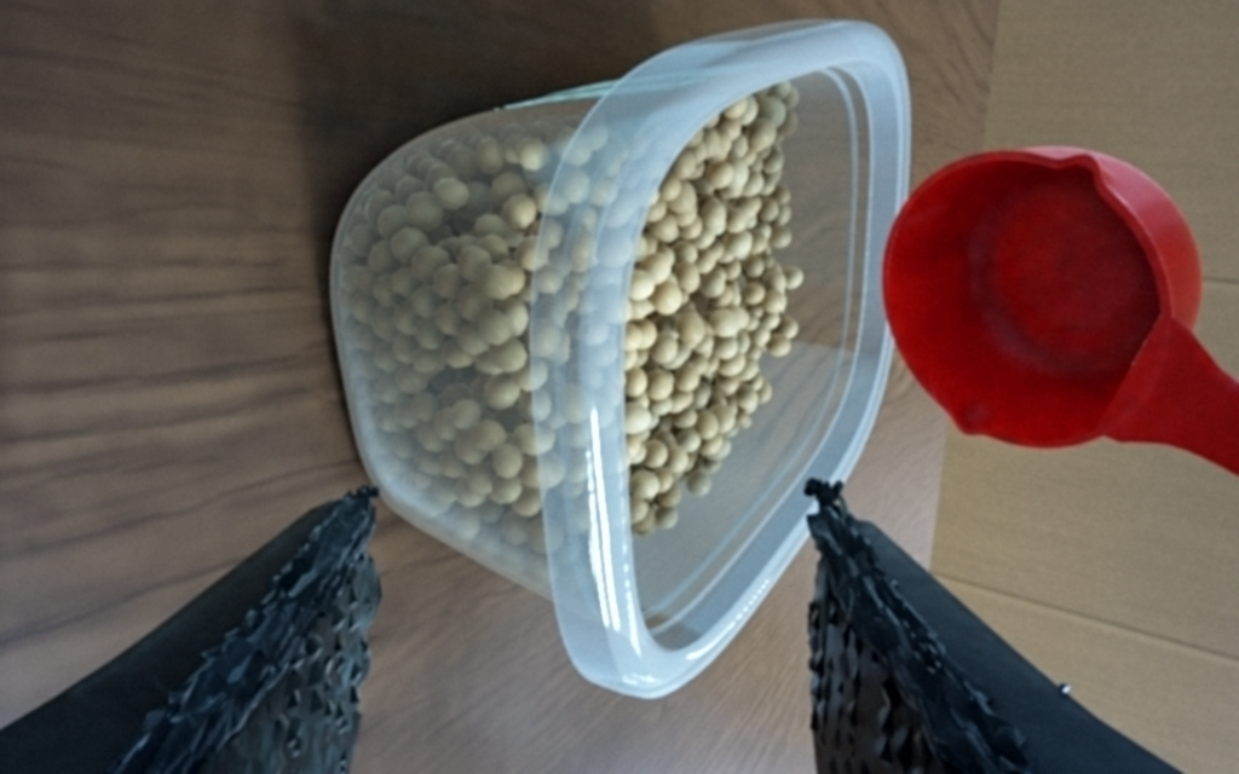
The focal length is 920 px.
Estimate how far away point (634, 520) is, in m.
0.201
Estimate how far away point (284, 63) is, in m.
0.161
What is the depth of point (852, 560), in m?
0.077
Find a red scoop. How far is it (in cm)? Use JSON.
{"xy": [1099, 283], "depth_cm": 20.8}
